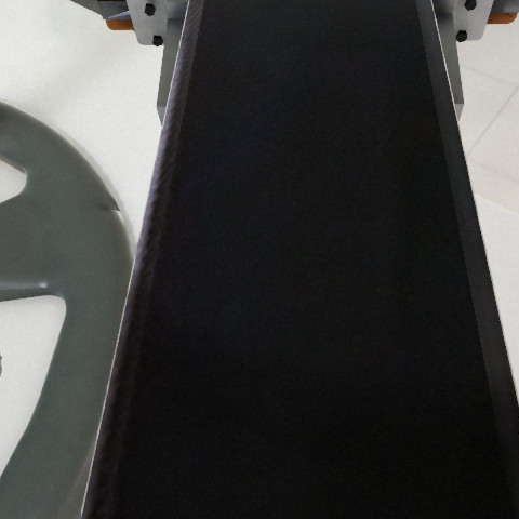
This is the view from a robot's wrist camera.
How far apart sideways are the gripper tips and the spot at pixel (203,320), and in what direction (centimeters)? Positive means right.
-1.5
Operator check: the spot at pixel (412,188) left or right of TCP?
right
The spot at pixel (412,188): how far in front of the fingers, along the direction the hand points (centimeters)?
3.5
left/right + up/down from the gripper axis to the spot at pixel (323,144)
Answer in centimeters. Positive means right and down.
0.4, -1.7
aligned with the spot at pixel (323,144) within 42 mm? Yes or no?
Yes
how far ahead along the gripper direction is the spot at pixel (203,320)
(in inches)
0.6
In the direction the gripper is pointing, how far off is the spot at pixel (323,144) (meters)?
0.045
